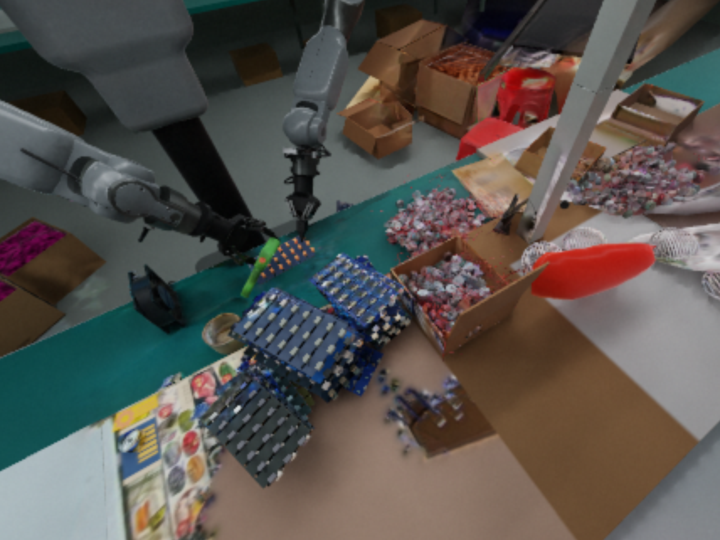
The range from the camera to the blue board panel at <359, 275> is 0.659 metres.
From where the picture was taken, the point at <216, 515> is about 0.548 metres away.
Judging by eye, the point at <248, 352> is 0.582 metres from the camera.
The point at <680, 379> sits 0.538 metres from the camera.
